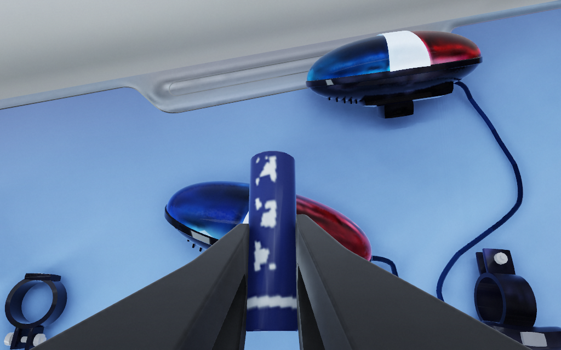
Gripper needs to go left or right to reach the cable seen at (476, 241)? Reply in plain English.
Measured against the claw, the cable seen at (476, 241) lies right.
Given the gripper's current pointing direction, how far ahead of the fingertips is the cable seen at (476, 241)? Use centimetres. Reply in plain English.
Along the tool axis, the cable seen at (476, 241) sits beyond the tool tip by 8.9 cm.
Work out whether, in its camera frame, the gripper shifts up or down to point straight at the cable seen at (476, 241). Reply in plain English.
To be aimed dead at the cable seen at (476, 241), I should move in my camera view down.
